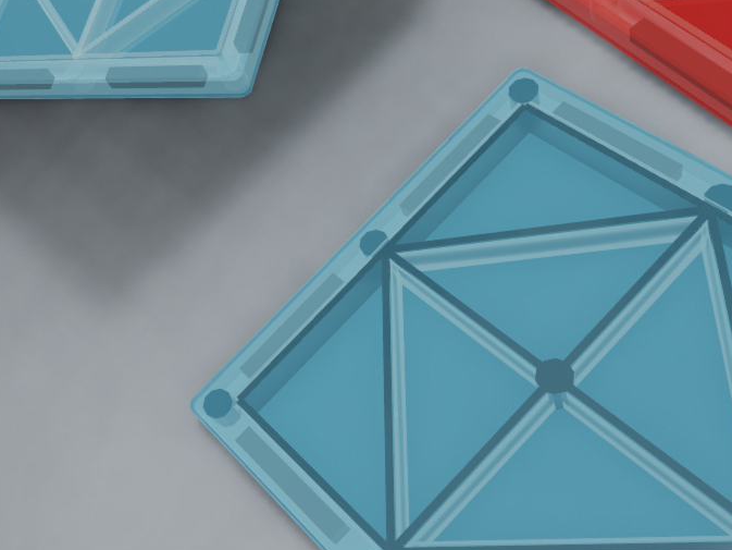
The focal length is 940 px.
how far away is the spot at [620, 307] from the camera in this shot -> The spot at [620, 307] is at a depth of 0.130 meters.
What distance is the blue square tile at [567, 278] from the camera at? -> The distance between the lens and the blue square tile at [567, 278] is 0.133 meters.
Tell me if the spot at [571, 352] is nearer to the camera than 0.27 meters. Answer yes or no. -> Yes
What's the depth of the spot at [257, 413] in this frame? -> The depth of the spot at [257, 413] is 0.135 meters.
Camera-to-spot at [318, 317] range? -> Measured from the camera, the spot at [318, 317] is 0.140 meters away.
